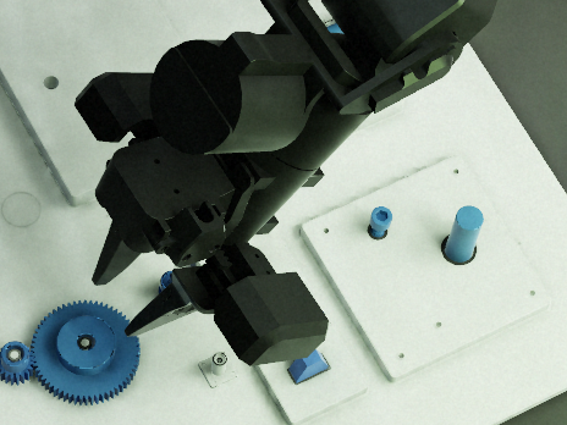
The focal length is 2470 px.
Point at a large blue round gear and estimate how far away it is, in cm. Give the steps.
Pixel: (80, 369)
Opposite edges: (32, 352), (140, 352)
Span in pixels = 140 - 32 = 108 px
Physical span ≈ 6.1 cm
Depth = focal length × physical span / span in pixels = 2470 × 6.1 / 108 = 139.5 cm
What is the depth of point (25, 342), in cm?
141.5
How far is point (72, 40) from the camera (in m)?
1.490
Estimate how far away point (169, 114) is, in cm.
122.8
